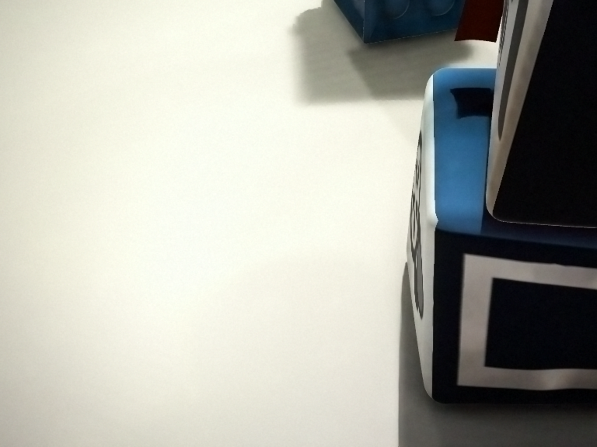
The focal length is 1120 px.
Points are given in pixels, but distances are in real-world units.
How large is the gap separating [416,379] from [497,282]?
0.07 meters

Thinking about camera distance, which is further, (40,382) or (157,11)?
(157,11)

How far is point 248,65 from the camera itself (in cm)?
50.5

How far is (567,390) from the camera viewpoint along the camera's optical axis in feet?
1.09

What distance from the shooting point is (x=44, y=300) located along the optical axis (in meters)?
0.39

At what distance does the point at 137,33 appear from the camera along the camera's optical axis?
530 millimetres

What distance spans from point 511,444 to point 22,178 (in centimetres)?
22.1

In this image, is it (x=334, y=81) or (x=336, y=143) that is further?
(x=334, y=81)

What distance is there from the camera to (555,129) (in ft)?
0.85

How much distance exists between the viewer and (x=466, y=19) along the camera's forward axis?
0.33m

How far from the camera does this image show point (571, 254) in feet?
0.96

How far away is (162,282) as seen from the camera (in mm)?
393

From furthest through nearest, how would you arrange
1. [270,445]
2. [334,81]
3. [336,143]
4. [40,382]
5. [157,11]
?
[157,11] → [334,81] → [336,143] → [40,382] → [270,445]

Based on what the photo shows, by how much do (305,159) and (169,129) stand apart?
61mm

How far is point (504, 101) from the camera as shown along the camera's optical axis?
0.894ft

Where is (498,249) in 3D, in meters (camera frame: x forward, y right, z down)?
(0.294, 0.053, 0.007)

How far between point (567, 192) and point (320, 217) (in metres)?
0.16

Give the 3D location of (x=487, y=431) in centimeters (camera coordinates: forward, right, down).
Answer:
(33.8, 5.7, 6.3)

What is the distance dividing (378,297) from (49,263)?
0.12 m

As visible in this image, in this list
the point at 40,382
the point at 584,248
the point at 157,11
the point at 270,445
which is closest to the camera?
the point at 584,248

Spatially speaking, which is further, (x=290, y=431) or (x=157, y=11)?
(x=157, y=11)

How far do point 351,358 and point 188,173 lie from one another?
0.12m

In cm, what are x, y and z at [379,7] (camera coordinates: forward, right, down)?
(51.0, 3.7, -9.9)
